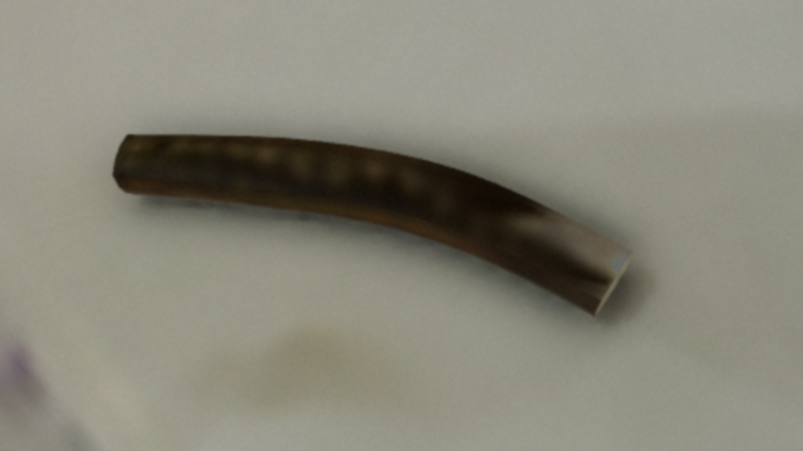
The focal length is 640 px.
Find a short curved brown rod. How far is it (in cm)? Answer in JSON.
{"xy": [477, 213], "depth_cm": 9.2}
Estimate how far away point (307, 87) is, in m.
0.119
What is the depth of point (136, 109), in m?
0.125
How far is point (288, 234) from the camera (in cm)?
10.8
